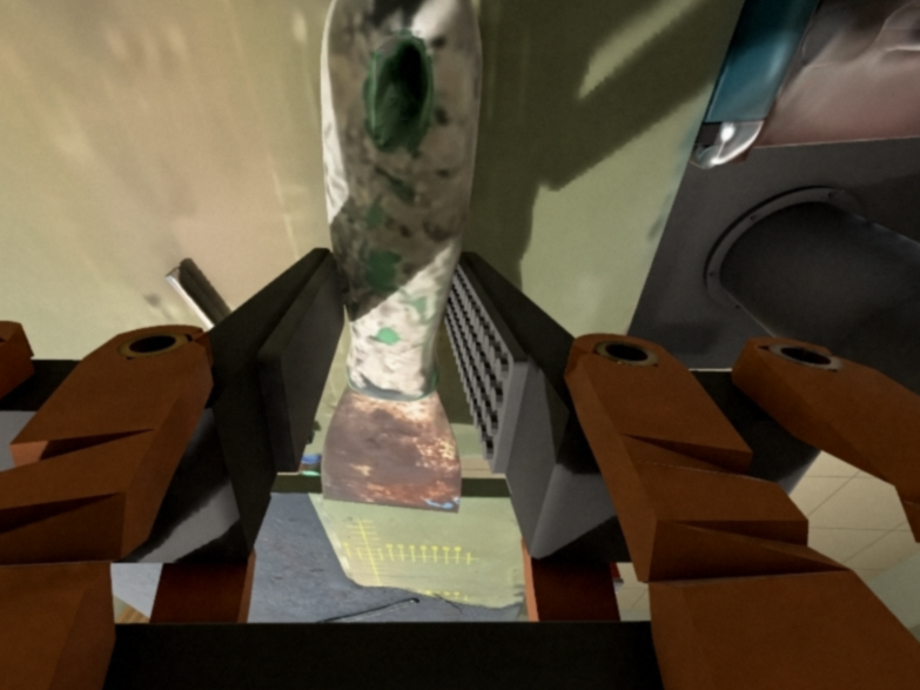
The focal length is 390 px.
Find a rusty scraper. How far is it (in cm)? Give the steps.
Location: (411, 232)
Edge pixels: (328, 222), (466, 222)
Apparent size = 466 − 328 = 138 px
True size ≈ 3.1 cm
Depth = focal length × true size / apparent size = 390 × 3.1 / 138 = 8.8 cm
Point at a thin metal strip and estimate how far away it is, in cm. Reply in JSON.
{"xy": [202, 310], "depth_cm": 17.9}
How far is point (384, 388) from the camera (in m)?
0.123
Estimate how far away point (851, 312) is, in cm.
41.4
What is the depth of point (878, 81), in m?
0.126
